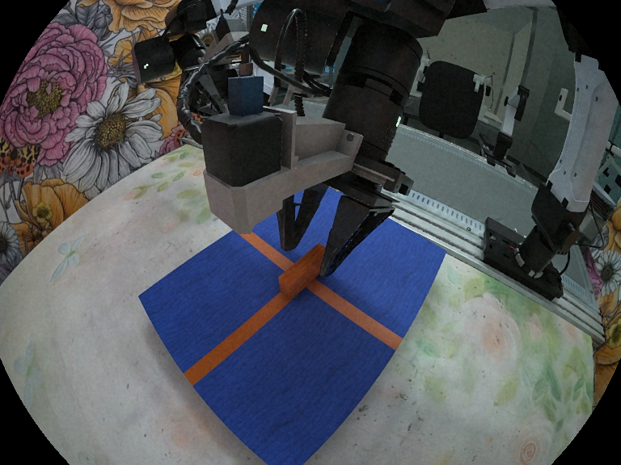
How far back from the lens is point column 540, row 307 (centimetres)? Roughly is fine. Don't use digits. Answer: Twenty-three centimetres
In this photo, does point column 234, row 82 lie less than 5 centimetres from the point the shot was taken from? (Y/N) Answer: N
In this picture, how far from the camera is point column 368, row 129 (centimetres)? Roughly is fine. Don't use digits. Answer: Fourteen centimetres
